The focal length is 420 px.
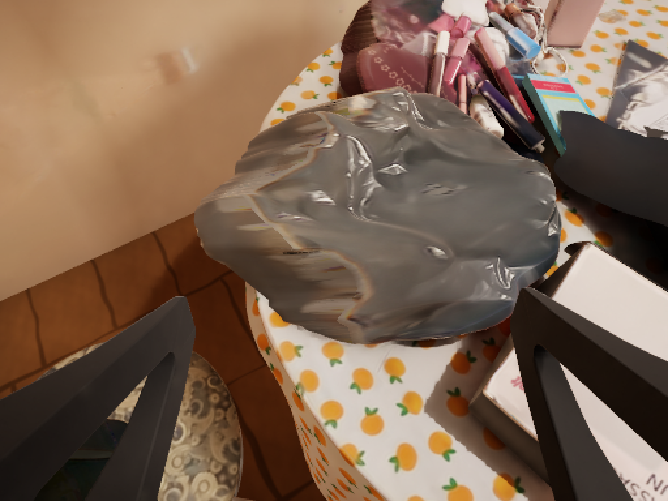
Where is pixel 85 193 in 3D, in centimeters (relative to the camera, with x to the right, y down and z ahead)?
(-69.1, -15.8, 118.2)

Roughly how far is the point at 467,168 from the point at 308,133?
15.8cm

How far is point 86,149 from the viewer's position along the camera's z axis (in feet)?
3.57

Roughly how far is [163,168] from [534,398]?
1.31 meters

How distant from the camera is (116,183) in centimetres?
121.1

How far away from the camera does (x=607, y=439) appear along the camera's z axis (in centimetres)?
27.1

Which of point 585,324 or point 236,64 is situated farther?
point 236,64

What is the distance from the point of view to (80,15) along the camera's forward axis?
0.87 m

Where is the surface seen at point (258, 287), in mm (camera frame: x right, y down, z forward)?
(-71, 35, 402)

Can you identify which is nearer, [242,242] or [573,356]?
[573,356]

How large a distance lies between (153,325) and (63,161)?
3.945 ft

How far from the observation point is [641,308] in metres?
0.30

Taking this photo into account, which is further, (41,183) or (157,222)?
(157,222)

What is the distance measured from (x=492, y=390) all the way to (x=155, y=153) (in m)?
1.16

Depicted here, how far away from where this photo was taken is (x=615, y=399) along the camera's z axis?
74 millimetres

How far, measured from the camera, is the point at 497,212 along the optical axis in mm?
342

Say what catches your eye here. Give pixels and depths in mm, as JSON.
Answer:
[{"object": "light blue needle packet", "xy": [546, 93], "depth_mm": 498}, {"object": "flat plastic packet", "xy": [636, 59], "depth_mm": 569}, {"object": "grey plastic bag", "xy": [429, 251], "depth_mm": 314}]

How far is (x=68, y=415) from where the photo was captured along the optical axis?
0.07 meters
